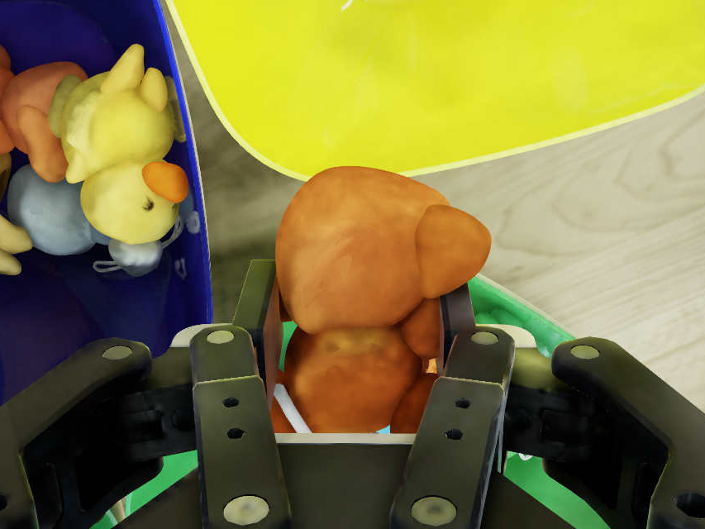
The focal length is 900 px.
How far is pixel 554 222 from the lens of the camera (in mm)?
405

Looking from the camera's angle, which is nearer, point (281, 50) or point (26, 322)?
point (281, 50)

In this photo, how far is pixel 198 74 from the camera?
0.988 ft

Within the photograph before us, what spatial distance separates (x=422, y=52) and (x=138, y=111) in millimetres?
112

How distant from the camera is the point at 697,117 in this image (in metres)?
0.382

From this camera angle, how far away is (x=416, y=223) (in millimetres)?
189

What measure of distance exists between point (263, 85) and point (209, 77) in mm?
30

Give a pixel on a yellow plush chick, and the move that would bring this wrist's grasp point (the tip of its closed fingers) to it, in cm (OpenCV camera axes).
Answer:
(120, 168), offset (-8.8, -4.4, 11.9)

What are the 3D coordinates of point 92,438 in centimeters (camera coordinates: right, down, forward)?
(-5.0, 3.4, 17.6)

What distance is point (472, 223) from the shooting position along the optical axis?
0.632 ft

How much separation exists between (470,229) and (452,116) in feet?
0.489

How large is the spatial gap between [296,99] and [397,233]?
165 mm

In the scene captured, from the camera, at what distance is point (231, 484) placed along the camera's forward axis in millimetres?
126

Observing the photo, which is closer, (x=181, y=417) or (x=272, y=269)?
(x=181, y=417)

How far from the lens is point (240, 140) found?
310mm

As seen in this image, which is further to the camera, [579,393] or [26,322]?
[26,322]

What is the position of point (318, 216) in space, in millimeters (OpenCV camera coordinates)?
(-7, -10, 190)

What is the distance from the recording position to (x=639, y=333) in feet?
1.396
